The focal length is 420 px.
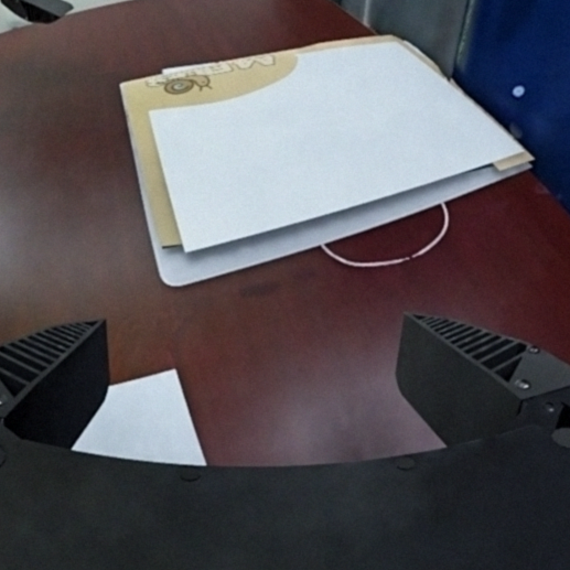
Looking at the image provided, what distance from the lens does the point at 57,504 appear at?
0.034m

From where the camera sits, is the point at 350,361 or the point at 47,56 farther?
the point at 47,56

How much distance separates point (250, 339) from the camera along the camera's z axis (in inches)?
9.06

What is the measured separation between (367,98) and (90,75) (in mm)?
289

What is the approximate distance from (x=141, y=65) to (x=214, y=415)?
14.10 inches

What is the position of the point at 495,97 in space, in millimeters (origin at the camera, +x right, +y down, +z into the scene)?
(199, -157, 320)

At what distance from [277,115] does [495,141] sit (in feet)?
0.624

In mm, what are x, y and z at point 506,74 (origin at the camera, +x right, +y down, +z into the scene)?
(202, -168, 295)

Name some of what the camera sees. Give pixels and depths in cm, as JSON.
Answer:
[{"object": "tan folder", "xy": [249, 251], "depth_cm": 25.7}]

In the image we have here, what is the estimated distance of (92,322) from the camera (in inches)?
4.70

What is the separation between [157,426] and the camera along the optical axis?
7.84 inches

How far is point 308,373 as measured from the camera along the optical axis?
0.222 m

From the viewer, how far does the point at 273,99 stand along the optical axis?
0.325 metres

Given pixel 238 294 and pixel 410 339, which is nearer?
pixel 410 339

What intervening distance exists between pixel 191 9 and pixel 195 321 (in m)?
0.451

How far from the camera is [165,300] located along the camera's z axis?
0.782 feet

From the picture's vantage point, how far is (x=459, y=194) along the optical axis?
290 mm

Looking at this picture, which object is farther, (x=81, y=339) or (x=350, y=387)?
(x=350, y=387)
